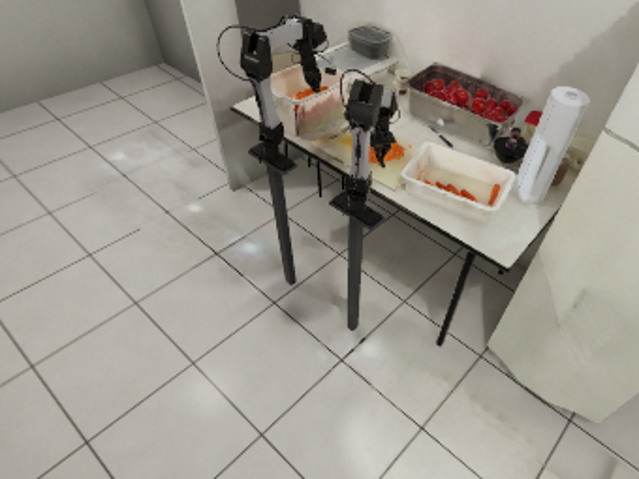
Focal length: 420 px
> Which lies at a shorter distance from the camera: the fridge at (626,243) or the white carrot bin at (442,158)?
fridge
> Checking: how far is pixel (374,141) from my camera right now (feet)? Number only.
5.3
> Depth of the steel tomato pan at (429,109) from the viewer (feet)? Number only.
6.4
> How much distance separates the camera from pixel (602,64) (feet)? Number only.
5.2
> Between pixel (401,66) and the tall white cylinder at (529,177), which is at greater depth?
pixel (401,66)
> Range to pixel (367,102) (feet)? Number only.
4.4
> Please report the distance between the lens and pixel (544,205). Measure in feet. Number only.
5.2
